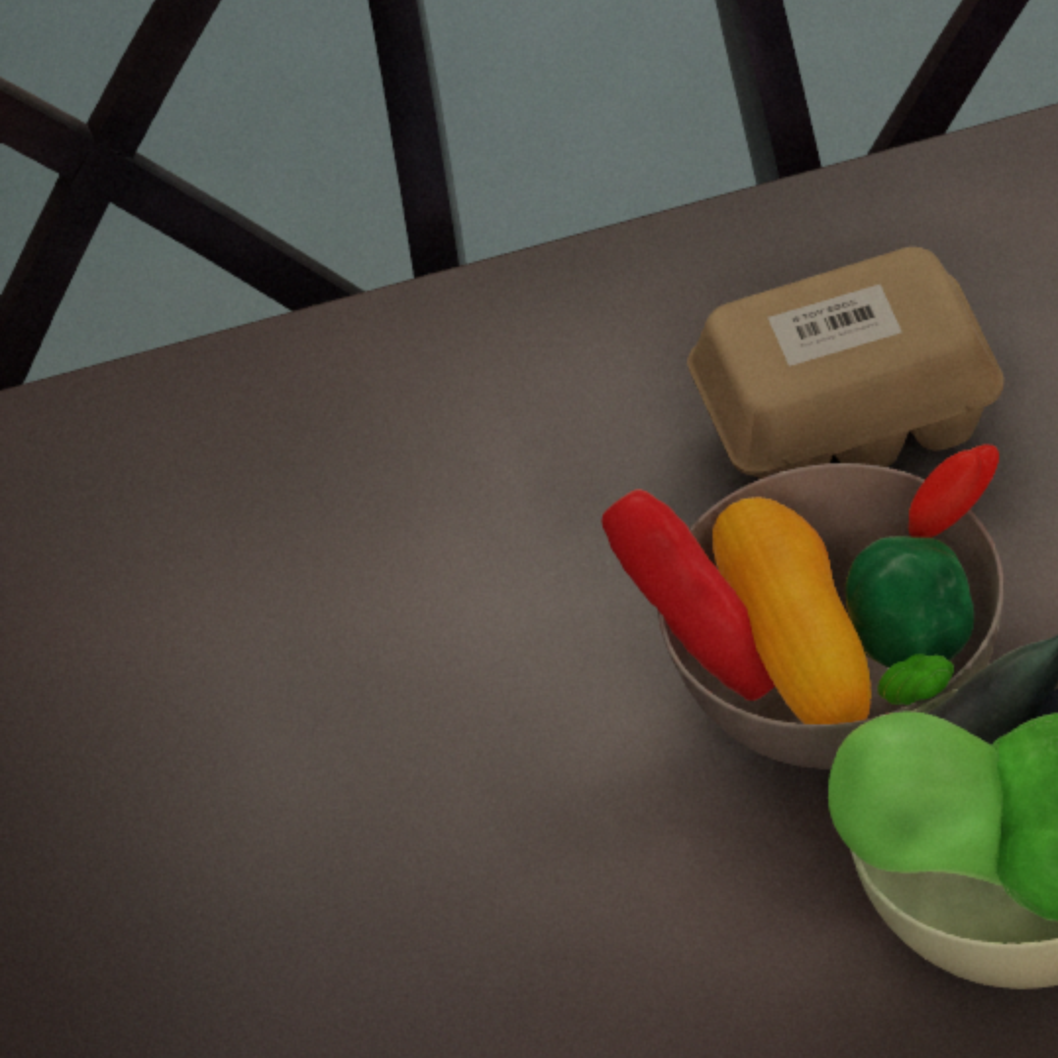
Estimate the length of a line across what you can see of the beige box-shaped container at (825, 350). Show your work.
Physical size: about 14.3 cm
Edge pixels: (708, 415), (980, 331)
Size in pixels = sqrt((980 - 708)^2 + (415 - 331)^2) = 285 px
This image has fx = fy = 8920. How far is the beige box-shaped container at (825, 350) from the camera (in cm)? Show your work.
Distance = focal length * physical size / size in pixels = 8920 * 14.3 / 285 = 447.6 cm
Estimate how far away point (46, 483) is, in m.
4.519
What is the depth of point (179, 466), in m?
4.522
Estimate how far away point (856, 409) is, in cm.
444.5
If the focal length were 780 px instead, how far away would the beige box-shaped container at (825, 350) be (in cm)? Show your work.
Distance = focal length * physical size / size in pixels = 780 * 14.3 / 285 = 39.1 cm
